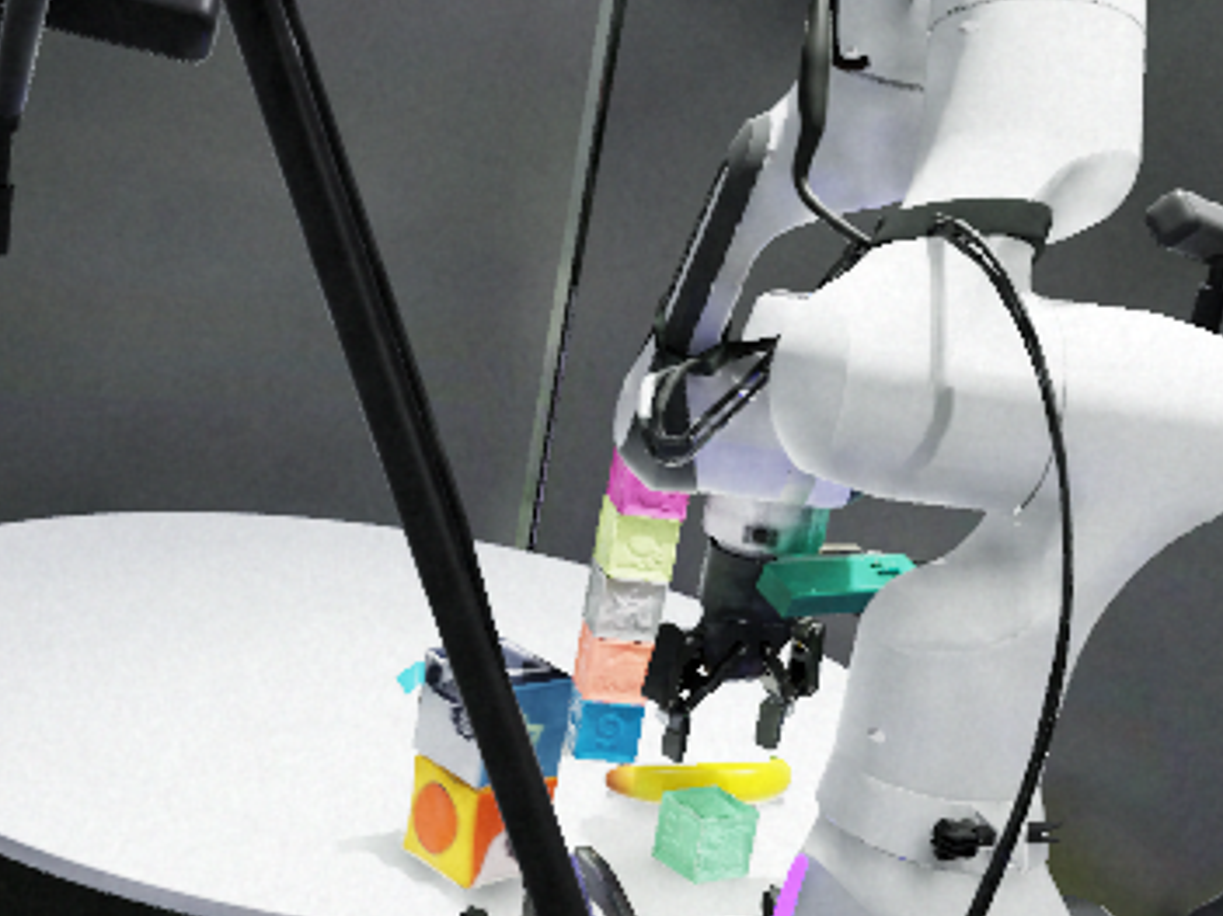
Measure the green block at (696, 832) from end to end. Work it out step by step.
Real size ≈ 7.2 cm
Endpoints: (656, 825), (751, 842)
Size in the image = √((751 - 656)² + (842 - 825)²) = 97 px
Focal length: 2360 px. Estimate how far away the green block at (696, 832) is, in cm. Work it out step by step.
Distance from the camera = focal length × real size / size in the image = 2360 × 7.2 / 97 = 175.2 cm
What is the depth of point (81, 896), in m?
2.681
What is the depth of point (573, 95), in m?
2.610
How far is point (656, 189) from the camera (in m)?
2.689
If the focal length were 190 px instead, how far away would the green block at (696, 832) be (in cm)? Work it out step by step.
Distance from the camera = focal length × real size / size in the image = 190 × 7.2 / 97 = 14.1 cm
